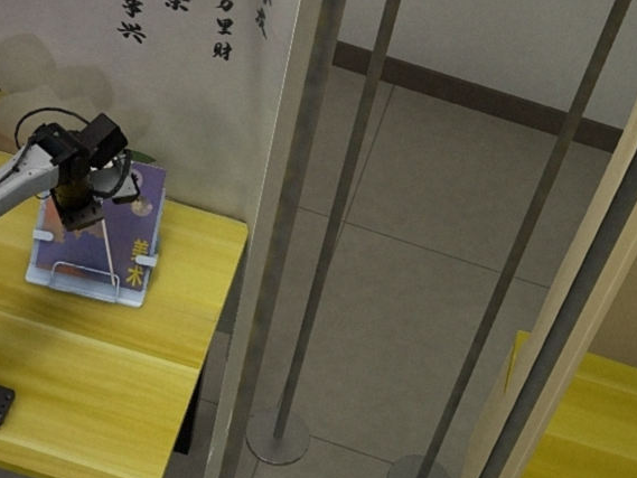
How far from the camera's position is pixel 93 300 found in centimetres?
276.1

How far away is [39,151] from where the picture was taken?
234.1cm

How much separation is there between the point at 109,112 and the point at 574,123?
0.791m

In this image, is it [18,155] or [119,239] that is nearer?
[18,155]

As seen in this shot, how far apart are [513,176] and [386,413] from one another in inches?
31.50

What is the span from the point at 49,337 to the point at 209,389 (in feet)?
2.952

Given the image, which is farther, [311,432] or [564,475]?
[311,432]

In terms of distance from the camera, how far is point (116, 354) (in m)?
2.703

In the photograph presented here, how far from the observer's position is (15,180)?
2.303m

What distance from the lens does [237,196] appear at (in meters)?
2.854

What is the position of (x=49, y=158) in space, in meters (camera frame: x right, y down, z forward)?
(-0.389, -0.117, 2.336)

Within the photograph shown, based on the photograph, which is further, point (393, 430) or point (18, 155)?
point (393, 430)

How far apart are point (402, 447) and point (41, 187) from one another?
143.9cm

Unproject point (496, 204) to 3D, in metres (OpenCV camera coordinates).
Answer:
(0.437, -0.085, 4.013)

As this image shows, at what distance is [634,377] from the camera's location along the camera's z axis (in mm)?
2840

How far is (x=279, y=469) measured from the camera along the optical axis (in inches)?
136.47

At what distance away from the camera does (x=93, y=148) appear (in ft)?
7.938
